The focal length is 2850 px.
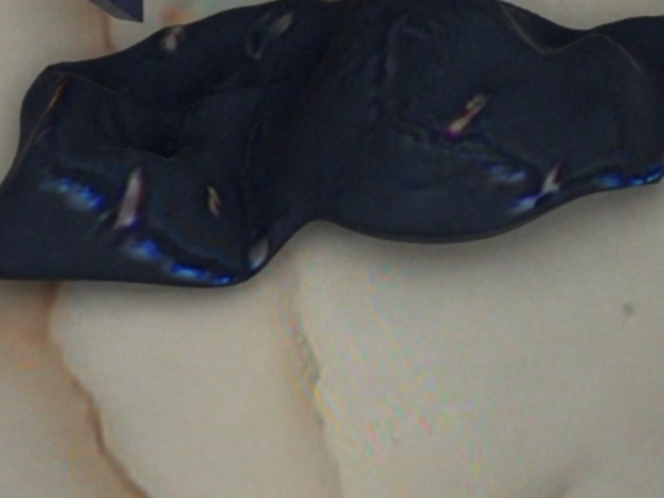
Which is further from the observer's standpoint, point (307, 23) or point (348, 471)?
point (307, 23)

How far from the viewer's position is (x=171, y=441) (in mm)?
750

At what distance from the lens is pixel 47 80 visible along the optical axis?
785mm

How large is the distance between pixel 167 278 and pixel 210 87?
0.226ft

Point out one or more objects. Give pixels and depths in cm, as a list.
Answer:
- dark navy cloth (505, 124): 74.4 cm

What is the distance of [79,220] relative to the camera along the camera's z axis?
75.2 centimetres

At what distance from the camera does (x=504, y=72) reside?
75.3 cm

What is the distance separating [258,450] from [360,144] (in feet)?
0.282

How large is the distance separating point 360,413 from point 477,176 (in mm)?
70

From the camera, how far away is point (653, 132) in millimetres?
772

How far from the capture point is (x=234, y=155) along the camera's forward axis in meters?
0.788

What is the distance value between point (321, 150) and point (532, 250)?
0.209 ft

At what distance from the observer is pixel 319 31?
0.799m

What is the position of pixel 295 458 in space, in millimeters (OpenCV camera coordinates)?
(-9, 55, 747)

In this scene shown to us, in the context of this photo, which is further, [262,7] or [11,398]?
[262,7]

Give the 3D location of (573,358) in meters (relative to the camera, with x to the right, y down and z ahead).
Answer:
(0.064, 0.029, 0.760)

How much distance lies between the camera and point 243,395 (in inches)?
29.77
